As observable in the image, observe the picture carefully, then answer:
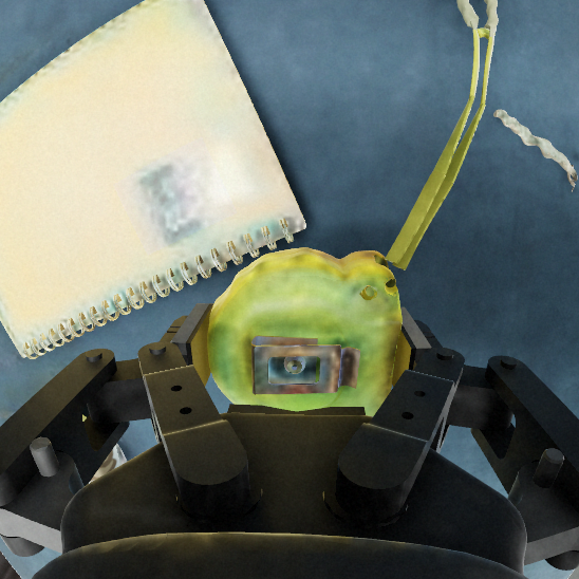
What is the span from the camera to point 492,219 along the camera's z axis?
203 mm

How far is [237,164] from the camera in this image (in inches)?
7.49

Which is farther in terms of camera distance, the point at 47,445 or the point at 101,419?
the point at 101,419

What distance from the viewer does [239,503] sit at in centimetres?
5.9

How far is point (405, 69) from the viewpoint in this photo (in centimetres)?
18.1

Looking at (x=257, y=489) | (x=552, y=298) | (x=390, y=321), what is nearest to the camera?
(x=257, y=489)

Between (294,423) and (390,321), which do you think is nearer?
(294,423)

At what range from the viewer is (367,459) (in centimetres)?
6.0

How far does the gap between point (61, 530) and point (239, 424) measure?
0.139 feet

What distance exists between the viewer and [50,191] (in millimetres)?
196

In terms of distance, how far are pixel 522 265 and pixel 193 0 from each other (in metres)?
0.228

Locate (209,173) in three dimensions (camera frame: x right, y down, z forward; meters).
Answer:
(-0.039, -0.057, 0.192)

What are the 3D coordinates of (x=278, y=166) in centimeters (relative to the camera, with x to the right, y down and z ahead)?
(-0.5, -5.9, 19.0)

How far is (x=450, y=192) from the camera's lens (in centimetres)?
20.0

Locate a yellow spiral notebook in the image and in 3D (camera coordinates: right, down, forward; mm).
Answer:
(56, 255), at (-133, -21, 208)

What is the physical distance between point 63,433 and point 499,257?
0.221 meters

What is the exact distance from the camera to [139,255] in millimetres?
206
